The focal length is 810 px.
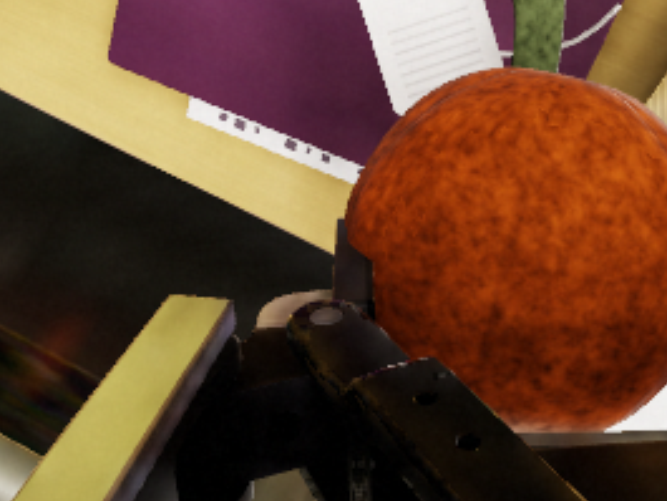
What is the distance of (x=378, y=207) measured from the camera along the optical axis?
14.3 centimetres

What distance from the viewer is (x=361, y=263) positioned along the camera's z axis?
142 millimetres

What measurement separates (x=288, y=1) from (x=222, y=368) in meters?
0.327

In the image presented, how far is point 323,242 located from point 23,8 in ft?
0.730

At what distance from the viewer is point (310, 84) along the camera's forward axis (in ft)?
1.400

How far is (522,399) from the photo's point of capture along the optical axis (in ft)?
0.454

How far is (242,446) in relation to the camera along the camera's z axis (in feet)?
0.403

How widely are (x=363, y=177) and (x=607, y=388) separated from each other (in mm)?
57

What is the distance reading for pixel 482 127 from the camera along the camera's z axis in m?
0.136

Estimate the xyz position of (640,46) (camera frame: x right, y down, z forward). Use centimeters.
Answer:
(14.7, -9.7, 37.3)

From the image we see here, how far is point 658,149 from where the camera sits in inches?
5.31

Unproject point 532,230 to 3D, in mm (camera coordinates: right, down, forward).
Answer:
(32, -3, 128)

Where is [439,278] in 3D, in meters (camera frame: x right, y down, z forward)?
(0.017, 0.004, 0.134)

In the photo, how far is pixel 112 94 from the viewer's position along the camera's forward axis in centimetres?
47.9

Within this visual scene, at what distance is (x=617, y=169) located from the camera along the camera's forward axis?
0.130 metres

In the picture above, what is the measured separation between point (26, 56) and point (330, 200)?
203 millimetres
